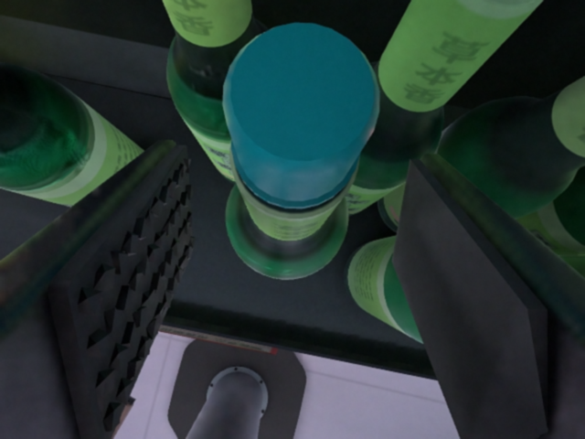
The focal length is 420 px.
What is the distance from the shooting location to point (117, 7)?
19.4 cm

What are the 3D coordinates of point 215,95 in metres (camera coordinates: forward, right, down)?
(0.147, -0.027, -0.043)

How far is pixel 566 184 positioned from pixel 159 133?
0.792ft

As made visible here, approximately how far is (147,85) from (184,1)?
0.654ft

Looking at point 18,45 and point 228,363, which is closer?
point 18,45

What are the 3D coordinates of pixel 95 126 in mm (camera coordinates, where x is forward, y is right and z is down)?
(176, -82, -39)

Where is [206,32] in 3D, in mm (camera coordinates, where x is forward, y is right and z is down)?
(115, -23, -51)

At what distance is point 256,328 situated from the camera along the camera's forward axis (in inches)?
11.04

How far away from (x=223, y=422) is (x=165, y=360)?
58.0 cm

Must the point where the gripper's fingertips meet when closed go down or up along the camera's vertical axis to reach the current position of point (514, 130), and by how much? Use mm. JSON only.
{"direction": "up", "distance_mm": 26}

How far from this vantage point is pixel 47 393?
4.2 centimetres

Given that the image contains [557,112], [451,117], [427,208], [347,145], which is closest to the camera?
[347,145]

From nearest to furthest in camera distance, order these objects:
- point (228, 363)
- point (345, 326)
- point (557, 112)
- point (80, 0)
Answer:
point (557, 112), point (80, 0), point (345, 326), point (228, 363)

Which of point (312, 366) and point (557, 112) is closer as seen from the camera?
point (557, 112)

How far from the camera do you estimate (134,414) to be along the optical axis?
1.480 metres

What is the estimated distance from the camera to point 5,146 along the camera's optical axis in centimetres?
14.2

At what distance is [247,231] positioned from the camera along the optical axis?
139 millimetres

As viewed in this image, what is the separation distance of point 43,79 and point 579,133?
0.177 meters

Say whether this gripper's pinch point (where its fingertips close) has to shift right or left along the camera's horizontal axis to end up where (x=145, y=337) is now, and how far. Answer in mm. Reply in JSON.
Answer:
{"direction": "left", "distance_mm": 23}

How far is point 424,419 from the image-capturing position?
1503mm

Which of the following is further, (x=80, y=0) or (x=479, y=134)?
(x=80, y=0)

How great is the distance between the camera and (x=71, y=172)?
16.8 cm

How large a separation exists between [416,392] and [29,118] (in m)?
1.607

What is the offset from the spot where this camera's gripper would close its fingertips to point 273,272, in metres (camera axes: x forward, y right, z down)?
(0.061, -0.008, 0.022)

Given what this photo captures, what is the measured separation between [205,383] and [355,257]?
4.509 feet

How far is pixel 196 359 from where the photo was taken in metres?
1.478

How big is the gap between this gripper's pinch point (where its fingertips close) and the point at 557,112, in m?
0.083
